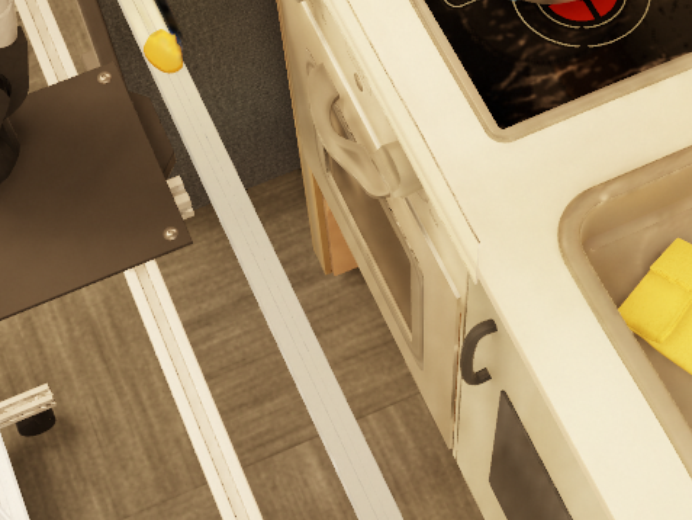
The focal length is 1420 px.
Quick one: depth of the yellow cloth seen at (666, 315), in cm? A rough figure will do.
89 cm
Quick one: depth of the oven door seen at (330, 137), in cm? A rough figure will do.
107 cm
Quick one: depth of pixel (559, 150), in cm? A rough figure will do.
89 cm
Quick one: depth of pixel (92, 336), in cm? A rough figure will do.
159 cm
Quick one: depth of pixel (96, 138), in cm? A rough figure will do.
87 cm
